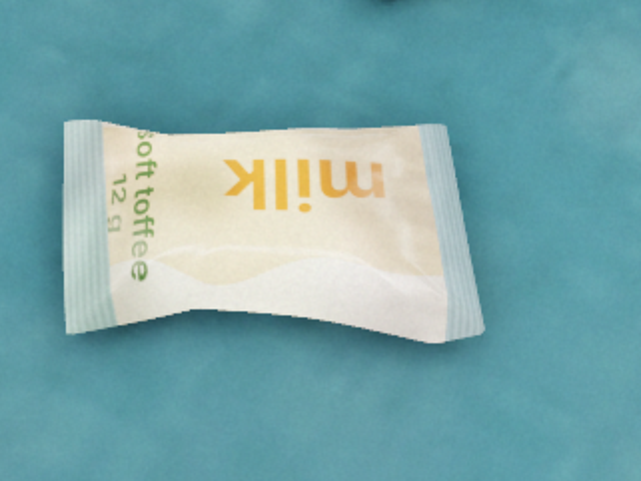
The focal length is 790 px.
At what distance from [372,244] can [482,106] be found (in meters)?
0.049

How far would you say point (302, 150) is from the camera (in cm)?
13.9

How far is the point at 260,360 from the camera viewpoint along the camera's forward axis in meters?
0.137

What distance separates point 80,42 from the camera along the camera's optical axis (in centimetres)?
16.2

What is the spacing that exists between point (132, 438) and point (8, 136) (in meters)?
0.064

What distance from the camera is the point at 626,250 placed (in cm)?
15.3

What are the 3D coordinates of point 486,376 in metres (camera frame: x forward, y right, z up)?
(0.139, 0.029, -0.024)

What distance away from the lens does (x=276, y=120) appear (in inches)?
6.25

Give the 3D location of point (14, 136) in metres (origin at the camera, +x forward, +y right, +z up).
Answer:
(0.151, -0.059, 0.020)

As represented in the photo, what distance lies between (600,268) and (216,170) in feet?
0.242

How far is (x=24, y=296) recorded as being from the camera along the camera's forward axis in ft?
0.451

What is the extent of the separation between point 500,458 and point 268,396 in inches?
1.60

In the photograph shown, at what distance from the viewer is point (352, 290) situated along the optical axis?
5.23 inches

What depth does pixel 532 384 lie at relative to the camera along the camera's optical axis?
0.140m

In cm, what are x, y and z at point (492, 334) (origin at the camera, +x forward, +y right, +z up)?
(14.3, 3.1, -1.7)

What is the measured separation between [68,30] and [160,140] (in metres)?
0.043

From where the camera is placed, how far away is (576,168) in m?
0.160

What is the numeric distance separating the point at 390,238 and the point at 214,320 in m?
0.034
